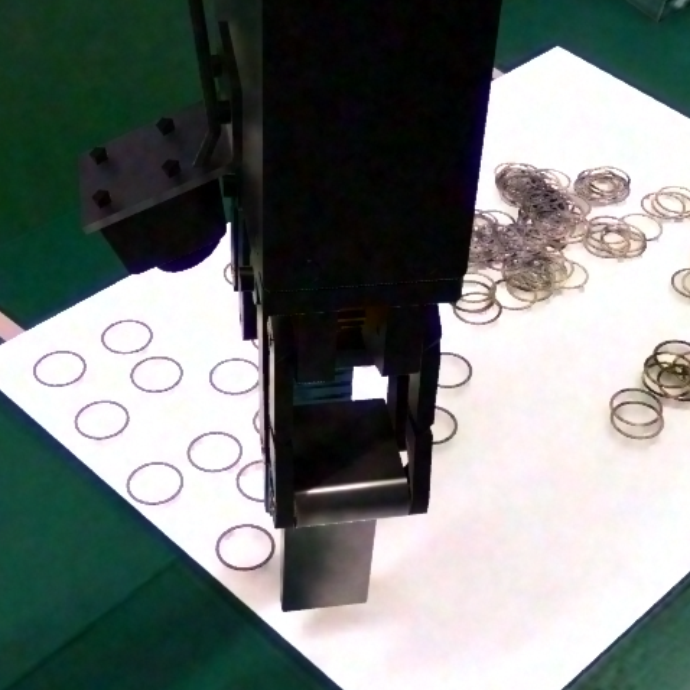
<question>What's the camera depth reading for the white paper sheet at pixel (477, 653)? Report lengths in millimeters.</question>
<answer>It's 376 millimeters away.</answer>
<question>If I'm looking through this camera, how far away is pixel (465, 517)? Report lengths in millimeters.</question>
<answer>Roughly 413 millimeters.</answer>
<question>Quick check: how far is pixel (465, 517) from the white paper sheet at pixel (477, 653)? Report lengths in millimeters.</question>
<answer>Around 50 millimeters, point to point.</answer>
